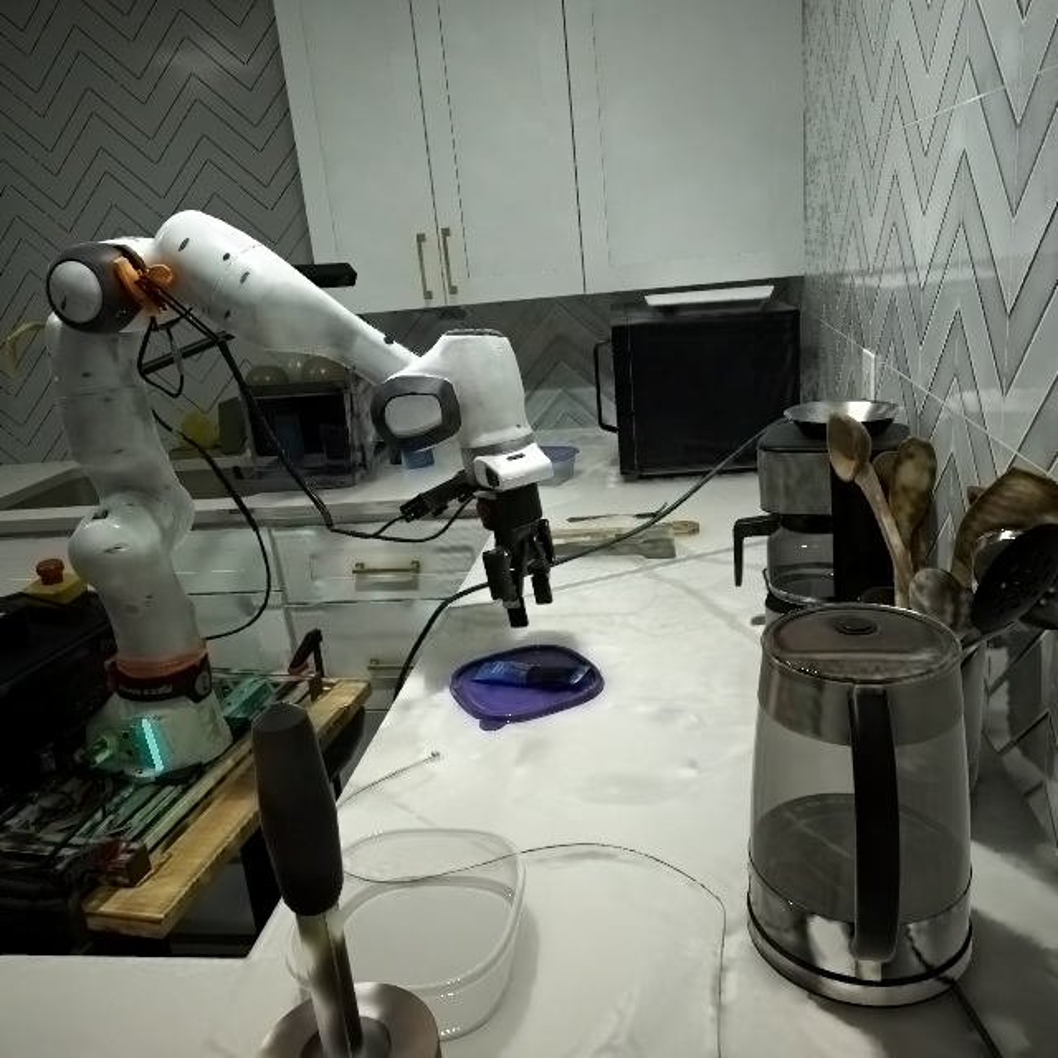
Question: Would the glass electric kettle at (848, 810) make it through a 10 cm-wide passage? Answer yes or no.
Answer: no

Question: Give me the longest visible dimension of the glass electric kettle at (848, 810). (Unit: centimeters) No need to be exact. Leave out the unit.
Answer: 25

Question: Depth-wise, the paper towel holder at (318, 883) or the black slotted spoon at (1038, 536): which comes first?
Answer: paper towel holder

